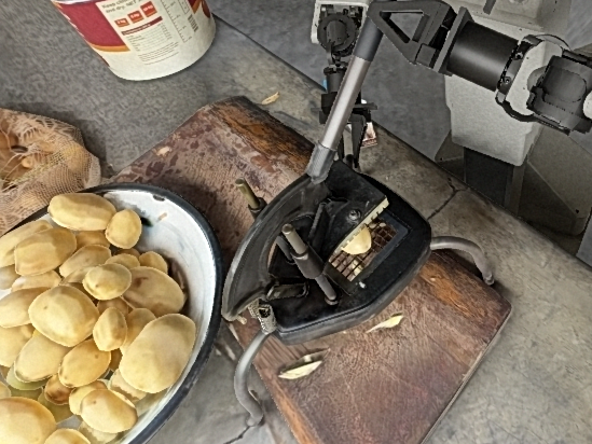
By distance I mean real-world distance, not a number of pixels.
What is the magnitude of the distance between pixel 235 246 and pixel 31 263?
0.30m

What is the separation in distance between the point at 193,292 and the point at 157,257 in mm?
101

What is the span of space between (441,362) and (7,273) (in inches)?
28.02

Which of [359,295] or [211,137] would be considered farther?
[211,137]

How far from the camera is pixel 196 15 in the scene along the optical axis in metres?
1.20

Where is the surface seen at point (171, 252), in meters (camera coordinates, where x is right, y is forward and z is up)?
(-0.208, 0.969, -0.046)

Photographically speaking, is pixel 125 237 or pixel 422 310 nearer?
pixel 422 310

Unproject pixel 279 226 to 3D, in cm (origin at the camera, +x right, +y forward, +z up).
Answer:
(-1.6, 59.8, -0.3)

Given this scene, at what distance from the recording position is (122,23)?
1.10 m

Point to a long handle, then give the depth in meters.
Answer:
(366, 52), 0.527 meters

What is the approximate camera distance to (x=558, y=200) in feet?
4.57

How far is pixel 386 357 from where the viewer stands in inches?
30.59

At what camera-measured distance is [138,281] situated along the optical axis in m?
0.89

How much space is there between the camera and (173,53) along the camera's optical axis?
120.4 cm

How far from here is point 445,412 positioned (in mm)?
757

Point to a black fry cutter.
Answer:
(296, 290)

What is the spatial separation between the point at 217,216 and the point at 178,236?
7.1 cm

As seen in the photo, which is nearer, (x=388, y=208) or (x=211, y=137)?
(x=388, y=208)

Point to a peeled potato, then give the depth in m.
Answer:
(74, 373), 0.810 m

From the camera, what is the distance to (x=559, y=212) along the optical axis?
1.41 metres
